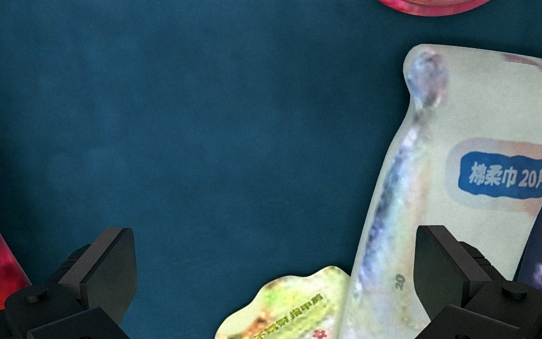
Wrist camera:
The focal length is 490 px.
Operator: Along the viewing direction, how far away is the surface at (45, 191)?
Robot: roughly 24 centimeters
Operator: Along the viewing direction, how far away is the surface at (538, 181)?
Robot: roughly 25 centimeters
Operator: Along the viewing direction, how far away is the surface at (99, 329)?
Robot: roughly 8 centimeters
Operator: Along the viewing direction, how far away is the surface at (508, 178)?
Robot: roughly 25 centimeters
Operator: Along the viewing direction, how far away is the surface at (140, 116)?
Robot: roughly 24 centimeters
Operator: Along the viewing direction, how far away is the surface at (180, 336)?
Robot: roughly 27 centimeters
